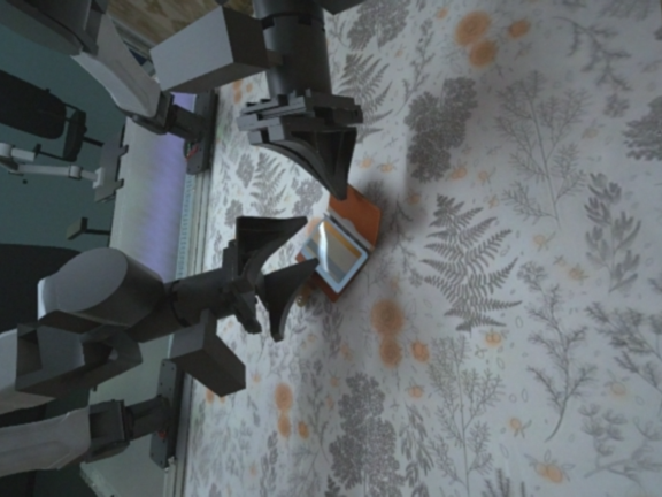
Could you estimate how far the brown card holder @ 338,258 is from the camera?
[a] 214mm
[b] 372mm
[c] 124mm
b
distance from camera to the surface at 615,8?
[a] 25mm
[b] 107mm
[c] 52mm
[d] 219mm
d
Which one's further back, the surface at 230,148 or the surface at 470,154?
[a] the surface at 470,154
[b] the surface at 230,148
b
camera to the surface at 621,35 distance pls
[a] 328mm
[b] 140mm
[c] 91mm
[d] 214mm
d
